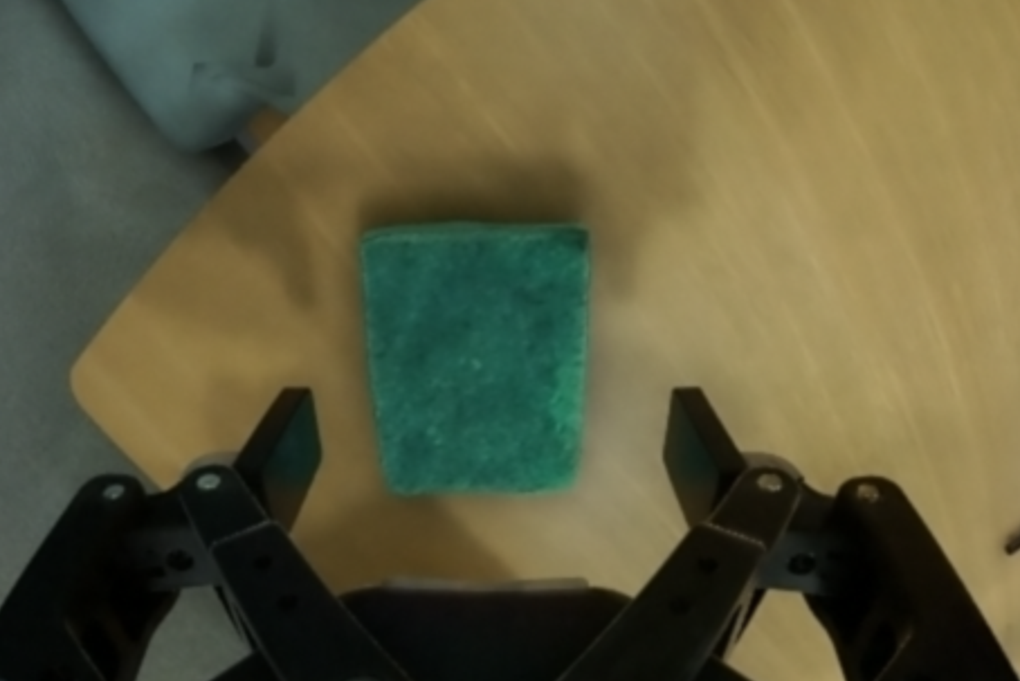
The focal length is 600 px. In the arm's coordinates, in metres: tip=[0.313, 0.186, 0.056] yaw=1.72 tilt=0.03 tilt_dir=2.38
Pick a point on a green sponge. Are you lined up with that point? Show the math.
Green sponge: at (515, 416)
Spot straight below the gripper: (491, 377)
Error right in the image ≈ 0.007 m
Error up in the image ≈ -0.011 m
Image right, in the arm's axes = (cos(yaw), sin(yaw)) = (cos(1.72), sin(1.72)) = (-0.149, 0.989)
Image up, in the arm's axes = (-sin(yaw), cos(yaw)) = (-0.989, -0.149)
Move = error right × image right + error up × image up = 0.007 × (-0.149, 0.989) + (-0.011) × (-0.989, -0.149) = (0.010, 0.009) m
New position = tip + move = (0.313, 0.186) + (0.010, 0.009) = (0.323, 0.195) m
Distance to move = √(0.010² + 0.009²) = 0.013 m
Lined up (within 0.02 m)? 0.013 < 0.02, so yes
